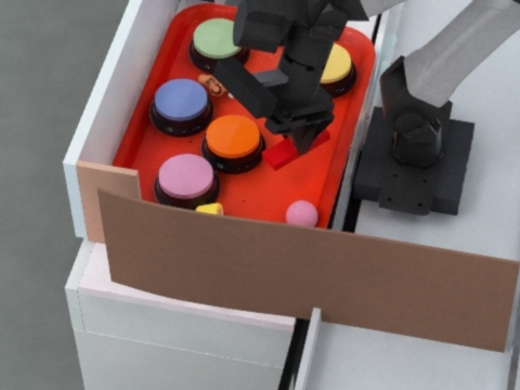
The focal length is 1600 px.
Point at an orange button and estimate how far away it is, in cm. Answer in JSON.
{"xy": [246, 143], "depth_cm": 211.0}
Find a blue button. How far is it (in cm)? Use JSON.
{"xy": [178, 107], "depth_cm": 214.6}
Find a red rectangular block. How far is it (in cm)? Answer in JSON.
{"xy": [277, 153], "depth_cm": 206.9}
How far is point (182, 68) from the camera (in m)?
2.24
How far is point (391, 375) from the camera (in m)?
1.96
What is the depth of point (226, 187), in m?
2.11
